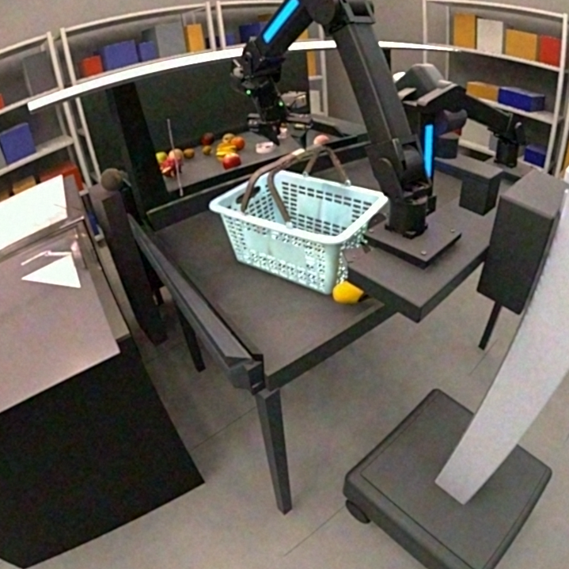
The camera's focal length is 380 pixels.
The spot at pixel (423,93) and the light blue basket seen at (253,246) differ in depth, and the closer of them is the spot at pixel (423,93).
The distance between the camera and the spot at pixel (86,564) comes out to 102.5 cm.
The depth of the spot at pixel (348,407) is 160.1 cm.
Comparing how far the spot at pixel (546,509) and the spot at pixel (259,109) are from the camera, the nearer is the spot at pixel (259,109).
